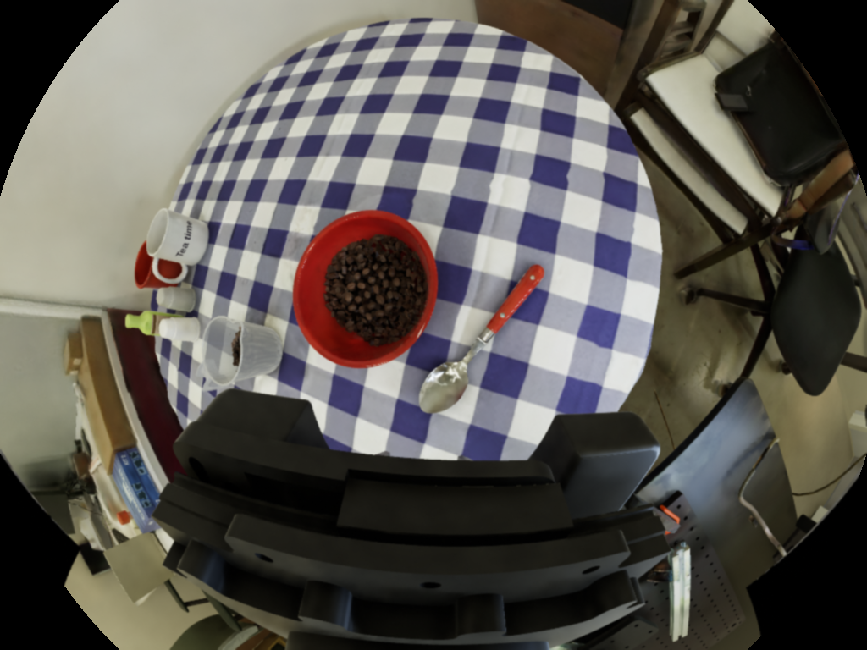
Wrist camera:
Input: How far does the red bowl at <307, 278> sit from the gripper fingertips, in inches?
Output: 10.1 inches
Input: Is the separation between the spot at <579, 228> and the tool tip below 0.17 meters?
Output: no
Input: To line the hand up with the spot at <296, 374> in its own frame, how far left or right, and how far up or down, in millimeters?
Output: left by 177 millimeters, down by 91 millimeters
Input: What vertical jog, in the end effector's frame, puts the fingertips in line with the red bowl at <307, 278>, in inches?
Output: up by 1.4 inches
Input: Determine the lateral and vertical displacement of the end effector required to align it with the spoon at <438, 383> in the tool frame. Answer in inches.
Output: right by 0.3 inches, down by 2.7 inches
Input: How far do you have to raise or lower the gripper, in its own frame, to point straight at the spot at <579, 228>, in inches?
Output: up by 3.7 inches
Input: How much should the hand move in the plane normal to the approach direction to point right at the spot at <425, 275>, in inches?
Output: left by 0.2 inches, up by 1.6 inches
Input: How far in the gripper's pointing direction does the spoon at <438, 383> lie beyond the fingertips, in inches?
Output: 6.5 inches
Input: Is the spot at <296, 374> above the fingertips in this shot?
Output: yes
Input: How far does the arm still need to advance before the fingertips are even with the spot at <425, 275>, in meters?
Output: 0.203 meters
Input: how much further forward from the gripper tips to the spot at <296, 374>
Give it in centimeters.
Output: 20.7 centimeters
